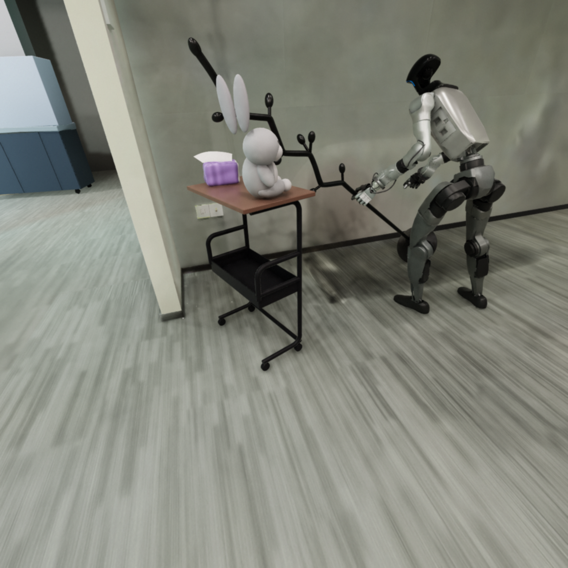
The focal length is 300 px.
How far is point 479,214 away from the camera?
1402 millimetres

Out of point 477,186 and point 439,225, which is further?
point 439,225

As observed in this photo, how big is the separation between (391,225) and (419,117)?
2.247 ft

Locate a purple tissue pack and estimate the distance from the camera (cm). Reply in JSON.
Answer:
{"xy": [226, 167], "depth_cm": 115.5}

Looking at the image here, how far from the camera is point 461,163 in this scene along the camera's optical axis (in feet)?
4.14

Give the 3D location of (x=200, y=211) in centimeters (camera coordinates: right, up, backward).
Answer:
(-54.6, 47.7, -196.3)

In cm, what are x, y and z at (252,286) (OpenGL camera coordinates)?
(-13.6, -1.1, -130.3)

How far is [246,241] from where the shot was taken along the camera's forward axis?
4.918ft

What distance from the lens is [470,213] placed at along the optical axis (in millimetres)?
1445

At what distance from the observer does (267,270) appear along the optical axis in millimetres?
1425

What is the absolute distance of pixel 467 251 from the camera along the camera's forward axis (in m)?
1.54

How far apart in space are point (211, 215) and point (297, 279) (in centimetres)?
103.8

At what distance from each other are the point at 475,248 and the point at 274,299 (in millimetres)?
1053

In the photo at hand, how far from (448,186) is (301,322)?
835 millimetres

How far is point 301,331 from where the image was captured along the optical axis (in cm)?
137.9

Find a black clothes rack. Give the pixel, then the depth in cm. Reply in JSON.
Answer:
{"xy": [305, 153], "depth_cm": 120.7}

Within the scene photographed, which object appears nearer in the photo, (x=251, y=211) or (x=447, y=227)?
(x=251, y=211)

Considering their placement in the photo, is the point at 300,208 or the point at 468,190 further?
the point at 468,190

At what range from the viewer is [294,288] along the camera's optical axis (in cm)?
124.7

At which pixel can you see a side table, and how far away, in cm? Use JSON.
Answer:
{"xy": [265, 278], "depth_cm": 135.8}
